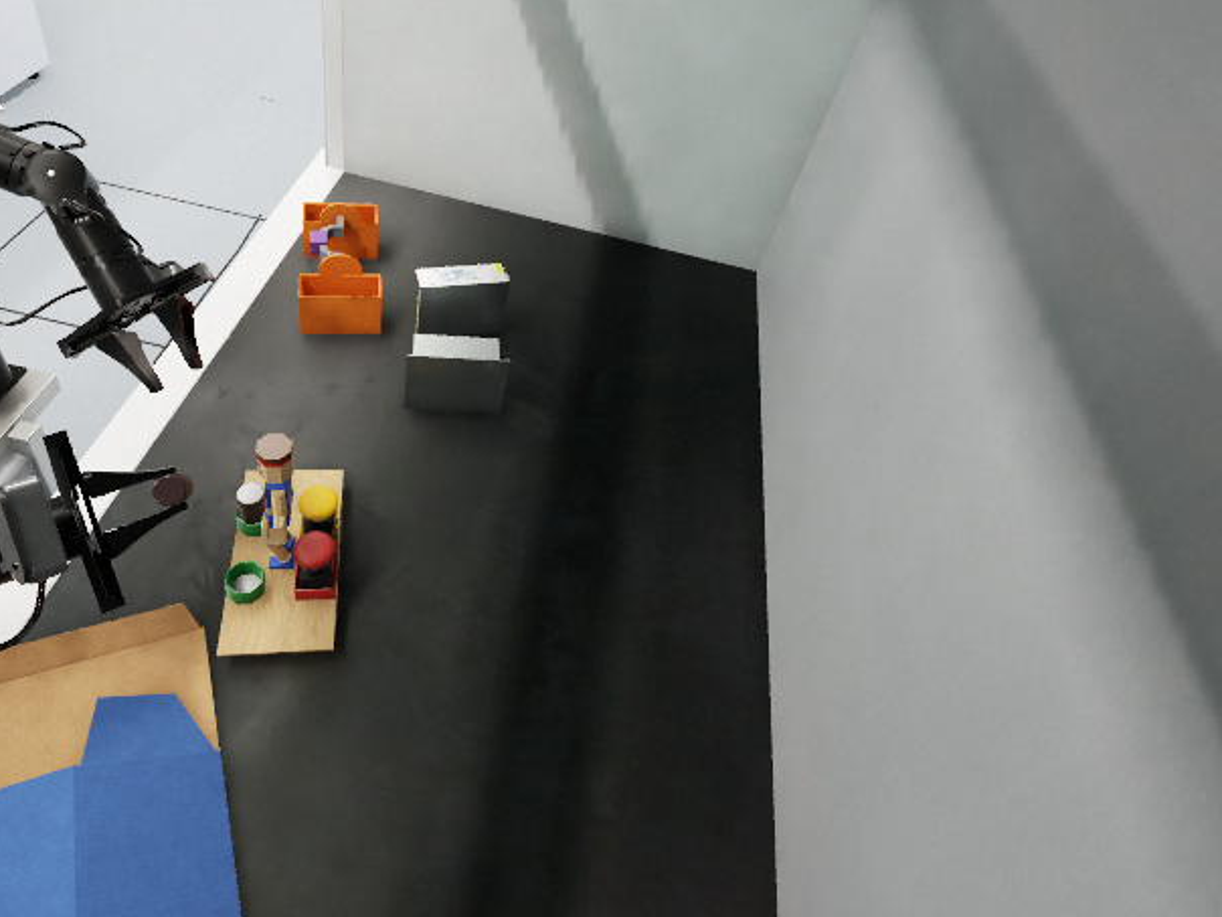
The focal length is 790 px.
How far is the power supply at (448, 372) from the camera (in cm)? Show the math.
True size ≈ 12.6 cm
Edge pixels: (407, 370), (507, 376)
Size in pixels = √((507 - 407)² + (376 - 370)²) = 100 px
Depth = focal length · true size / size in pixels = 790 · 12.6 / 100 = 99.5 cm
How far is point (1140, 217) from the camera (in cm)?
45.6
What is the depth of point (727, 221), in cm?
132.9
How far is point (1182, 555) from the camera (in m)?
0.372
